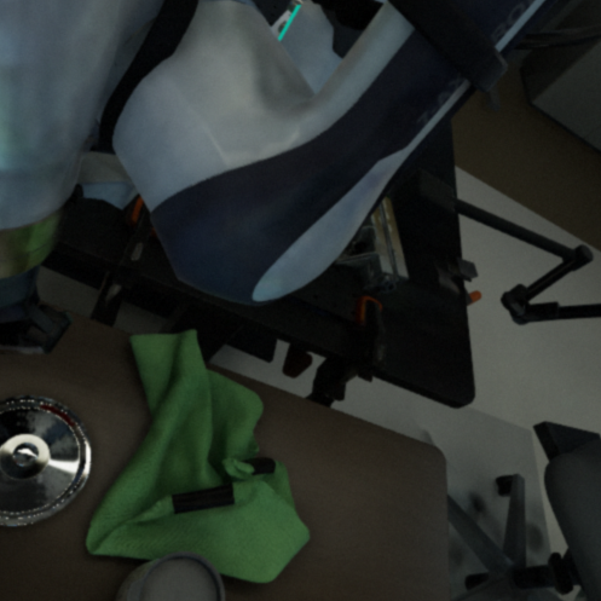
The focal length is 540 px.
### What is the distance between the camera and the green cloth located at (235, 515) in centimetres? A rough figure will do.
44 centimeters.

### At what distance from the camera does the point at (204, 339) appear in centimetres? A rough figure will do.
75 centimeters.

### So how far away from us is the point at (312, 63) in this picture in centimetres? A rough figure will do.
64 centimeters.

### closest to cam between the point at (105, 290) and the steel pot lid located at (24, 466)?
The steel pot lid located at (24, 466).

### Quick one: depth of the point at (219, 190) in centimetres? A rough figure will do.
21 centimeters.

